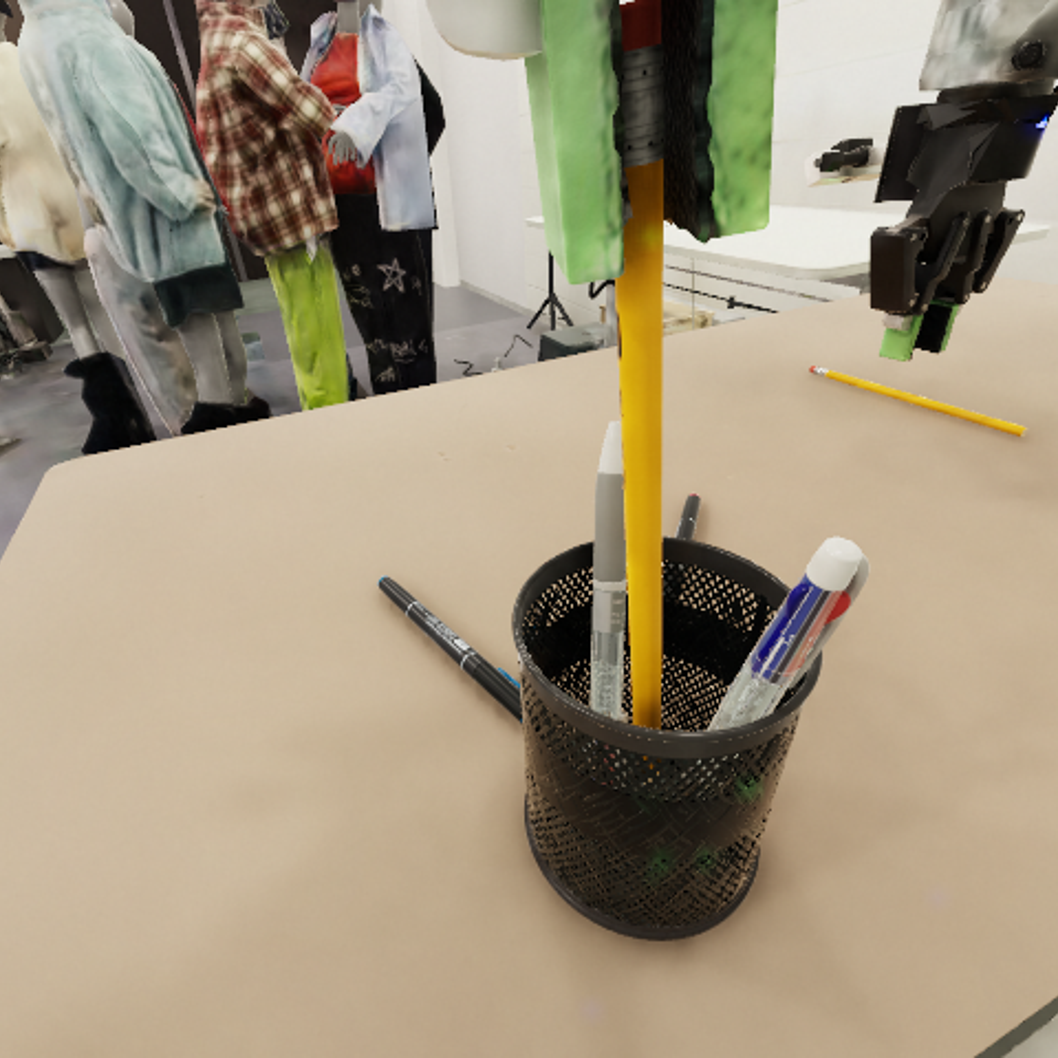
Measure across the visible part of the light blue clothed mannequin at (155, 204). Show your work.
Physical size ≈ 36.7 cm
Opposite edges: (97, 230), (211, 180)
Apparent size = √((211 - 97)² + (230 - 180)²) = 124 px
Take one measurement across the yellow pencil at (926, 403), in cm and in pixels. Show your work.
Physical size ≈ 18.2 cm
Opposite edges: (809, 369), (1026, 433)
Apparent size = √((1026 - 809)² + (433 - 369)²) = 226 px
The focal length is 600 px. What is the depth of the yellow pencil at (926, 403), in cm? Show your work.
Depth = focal length · physical size / apparent size = 600 · 18.2 / 226 = 48.3 cm
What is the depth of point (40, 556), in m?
0.407
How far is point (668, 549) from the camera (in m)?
0.201
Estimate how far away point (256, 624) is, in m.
0.330
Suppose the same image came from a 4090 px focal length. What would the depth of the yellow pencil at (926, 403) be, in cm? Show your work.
Depth = focal length · physical size / apparent size = 4090 · 18.2 / 226 = 329.4 cm
